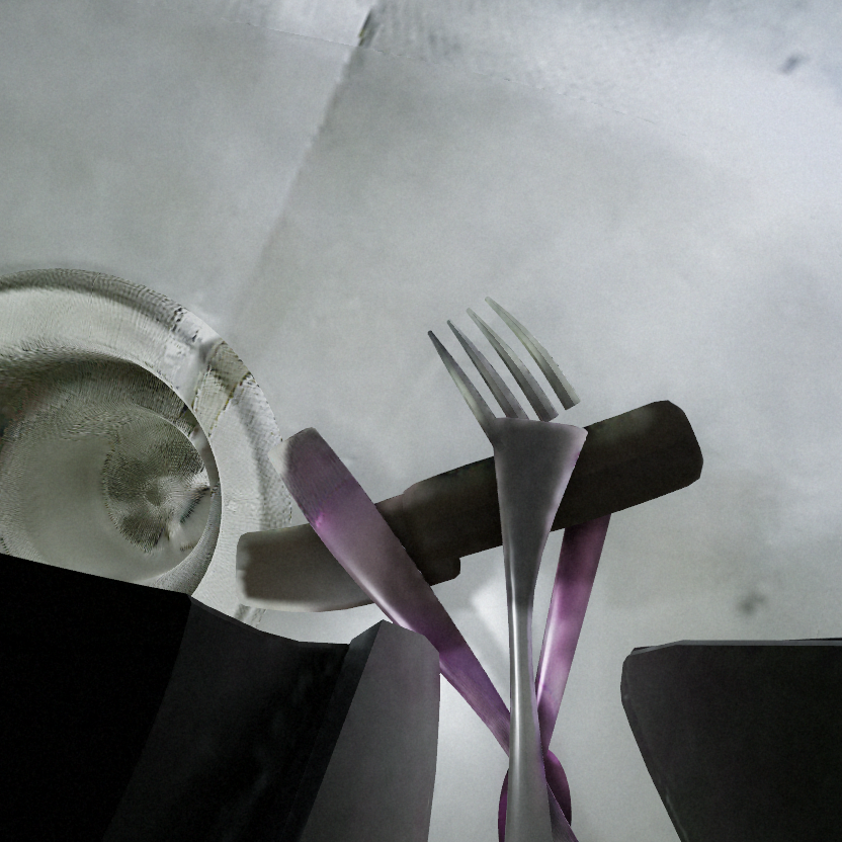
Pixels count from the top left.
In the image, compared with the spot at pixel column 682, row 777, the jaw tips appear higher.
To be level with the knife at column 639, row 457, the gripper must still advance 2 cm.
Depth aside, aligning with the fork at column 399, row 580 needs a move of 3 cm left and 0 cm up.
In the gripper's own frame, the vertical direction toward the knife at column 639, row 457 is up.
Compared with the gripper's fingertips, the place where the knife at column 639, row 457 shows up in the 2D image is higher.
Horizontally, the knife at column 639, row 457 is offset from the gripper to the right.
